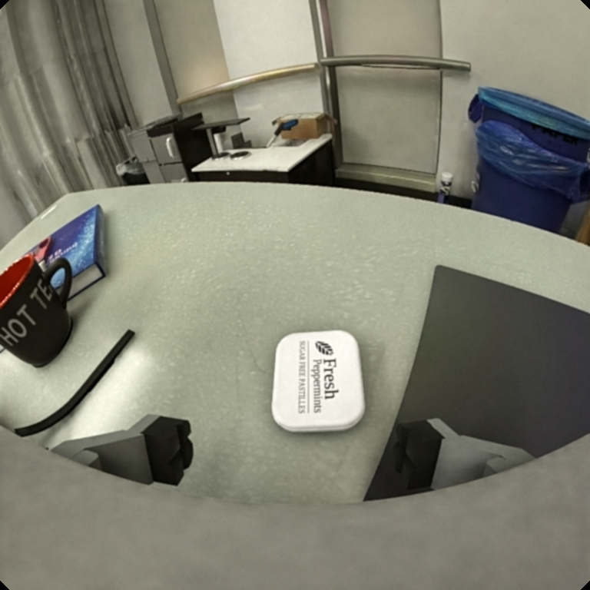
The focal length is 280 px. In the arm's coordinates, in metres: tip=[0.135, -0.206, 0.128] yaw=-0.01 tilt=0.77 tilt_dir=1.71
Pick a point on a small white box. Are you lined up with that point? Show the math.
Small white box: at (308, 399)
Spot straight below the gripper: (309, 468)
Gap right in the picture ≈ 0.002 m
Gap up in the picture ≈ 0.034 m
Picture right, in the arm's axes = (cos(yaw), sin(yaw)) = (cos(-0.01), sin(-0.01)) = (1.000, -0.010)
Picture up, in the arm's axes = (-sin(yaw), cos(yaw)) = (0.010, 1.000)
Move = gap right · picture right + gap up · picture up = 0.002 · (1.000, -0.010) + 0.034 · (0.010, 1.000) = (0.002, 0.034) m
Goal = tip + move = (0.135, -0.206) + (0.002, 0.034) = (0.137, -0.172) m
Distance to move = √(0.002² + 0.034²) = 0.034 m
Lined up (within 0.02 m)? 0.034 ≥ 0.02, so no
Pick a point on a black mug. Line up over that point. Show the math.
Black mug: at (24, 334)
Spot straight below the gripper: (309, 468)
Gap right in the picture ≈ -0.238 m
Gap up in the picture ≈ 0.063 m
Picture right, in the arm's axes = (cos(yaw), sin(yaw)) = (cos(-0.01), sin(-0.01)) = (1.000, -0.010)
Picture up, in the arm's axes = (-sin(yaw), cos(yaw)) = (0.010, 1.000)
Move = gap right · picture right + gap up · picture up = -0.238 · (1.000, -0.010) + 0.063 · (0.010, 1.000) = (-0.237, 0.065) m
Goal = tip + move = (0.135, -0.206) + (-0.237, 0.065) = (-0.102, -0.141) m
Distance to move = √((-0.237)² + 0.065²) = 0.246 m
Already lined up (within 0.02 m)? 0.246 ≥ 0.02, so no
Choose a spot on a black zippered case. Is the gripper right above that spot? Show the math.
Black zippered case: at (109, 356)
Spot straight below the gripper: (309, 468)
Gap right in the picture ≈ -0.159 m
Gap up in the picture ≈ 0.070 m
Picture right, in the arm's axes = (cos(yaw), sin(yaw)) = (cos(-0.01), sin(-0.01)) = (1.000, -0.010)
Picture up, in the arm's axes = (-sin(yaw), cos(yaw)) = (0.010, 1.000)
Move = gap right · picture right + gap up · picture up = -0.159 · (1.000, -0.010) + 0.070 · (0.010, 1.000) = (-0.158, 0.072) m
Goal = tip + move = (0.135, -0.206) + (-0.158, 0.072) = (-0.023, -0.134) m
Distance to move = √((-0.158)² + 0.072²) = 0.174 m
Lined up (within 0.02 m)? 0.174 ≥ 0.02, so no
